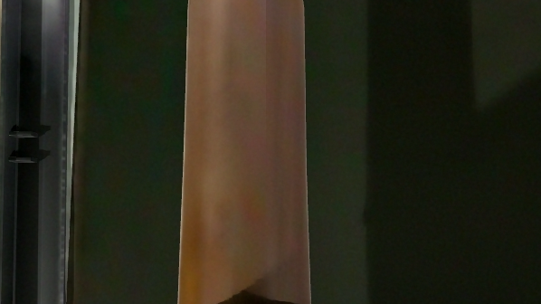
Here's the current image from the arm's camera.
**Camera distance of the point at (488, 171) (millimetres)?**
178 mm.

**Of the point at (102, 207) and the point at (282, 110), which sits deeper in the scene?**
The point at (102, 207).

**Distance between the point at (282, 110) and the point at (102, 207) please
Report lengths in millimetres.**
83 mm.

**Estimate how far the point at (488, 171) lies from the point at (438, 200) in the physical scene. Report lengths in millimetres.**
18 mm.

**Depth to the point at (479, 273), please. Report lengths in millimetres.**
175 mm.

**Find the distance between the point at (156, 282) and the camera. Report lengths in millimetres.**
169 mm.

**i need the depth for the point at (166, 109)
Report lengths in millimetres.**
174 mm.

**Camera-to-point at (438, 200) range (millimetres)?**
176 mm.

